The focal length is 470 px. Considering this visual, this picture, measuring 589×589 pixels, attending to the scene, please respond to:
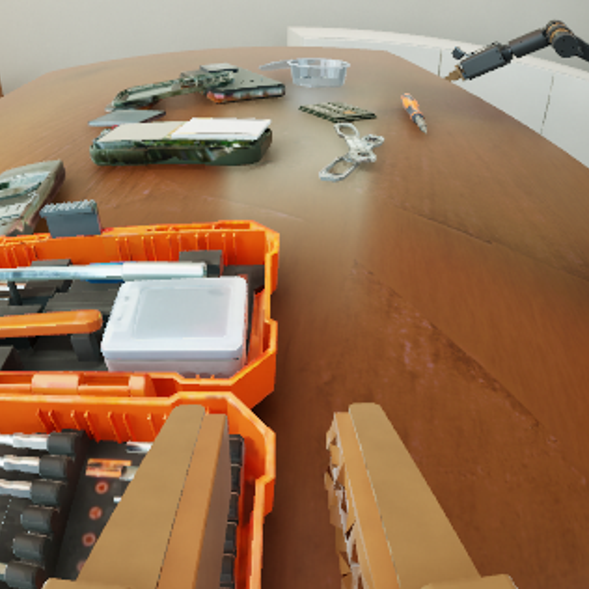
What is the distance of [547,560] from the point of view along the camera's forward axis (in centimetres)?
9.4

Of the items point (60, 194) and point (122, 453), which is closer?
point (122, 453)

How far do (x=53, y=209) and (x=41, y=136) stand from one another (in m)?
0.283

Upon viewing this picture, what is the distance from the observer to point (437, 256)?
0.678 feet

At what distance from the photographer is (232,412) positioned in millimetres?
112

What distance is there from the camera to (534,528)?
10.1cm

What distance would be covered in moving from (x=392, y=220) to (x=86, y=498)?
0.187 meters

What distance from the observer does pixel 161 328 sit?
0.405ft

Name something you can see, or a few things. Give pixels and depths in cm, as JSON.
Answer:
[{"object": "silver extension bar", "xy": [159, 273], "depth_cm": 14.6}]

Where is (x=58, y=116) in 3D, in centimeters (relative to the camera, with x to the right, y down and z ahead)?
(-25.1, -20.4, 44.7)

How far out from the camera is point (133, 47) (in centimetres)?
153.2

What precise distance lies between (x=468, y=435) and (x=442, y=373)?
0.083ft

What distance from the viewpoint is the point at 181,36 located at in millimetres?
1536

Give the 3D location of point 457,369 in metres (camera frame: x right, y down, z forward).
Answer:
(0.054, 0.024, 0.149)

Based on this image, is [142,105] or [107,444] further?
[142,105]

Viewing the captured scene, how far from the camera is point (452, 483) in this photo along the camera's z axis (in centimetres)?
11.3

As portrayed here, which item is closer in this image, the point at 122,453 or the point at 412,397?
the point at 122,453

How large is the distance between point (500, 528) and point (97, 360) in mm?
129
